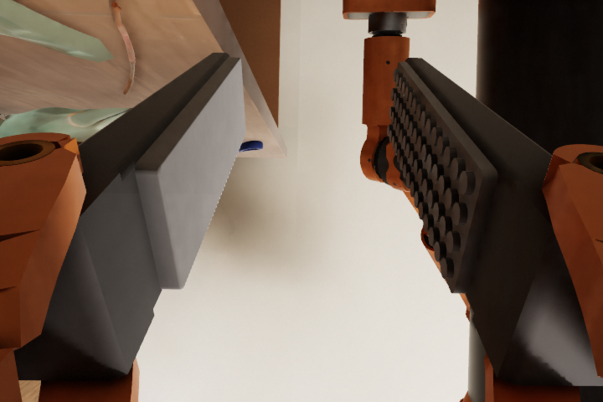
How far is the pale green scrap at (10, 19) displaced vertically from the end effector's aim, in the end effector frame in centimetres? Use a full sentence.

In the wrist view, the vertical jog that puts the tool tip in line with the pale green scrap at (10, 19) is 0.5 cm up.

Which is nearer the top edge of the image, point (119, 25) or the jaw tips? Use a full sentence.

Point (119, 25) is nearer the top of the image than the jaw tips.

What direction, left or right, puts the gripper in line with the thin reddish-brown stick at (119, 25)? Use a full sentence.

With the gripper as reference, the thin reddish-brown stick at (119, 25) sits to the left.

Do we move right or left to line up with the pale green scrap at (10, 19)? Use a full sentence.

With the gripper as reference, the pale green scrap at (10, 19) sits to the left.

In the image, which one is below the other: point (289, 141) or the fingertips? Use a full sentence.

Point (289, 141) appears below the fingertips in the image.

